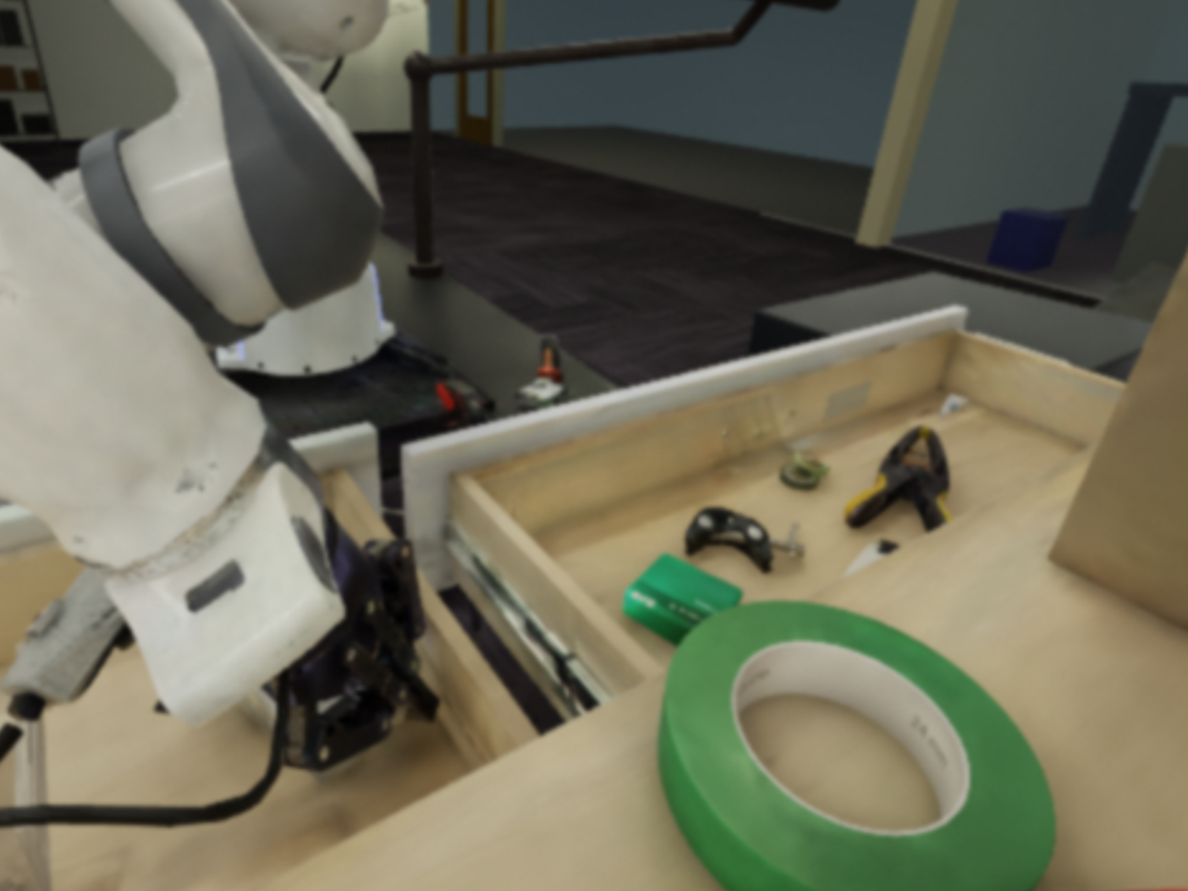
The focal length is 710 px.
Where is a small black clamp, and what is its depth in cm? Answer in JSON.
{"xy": [747, 529], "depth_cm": 59.7}
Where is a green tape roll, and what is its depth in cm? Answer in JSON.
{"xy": [993, 778], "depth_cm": 22.3}
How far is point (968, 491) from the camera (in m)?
0.705
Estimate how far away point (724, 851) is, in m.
0.209
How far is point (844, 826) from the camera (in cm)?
20.7
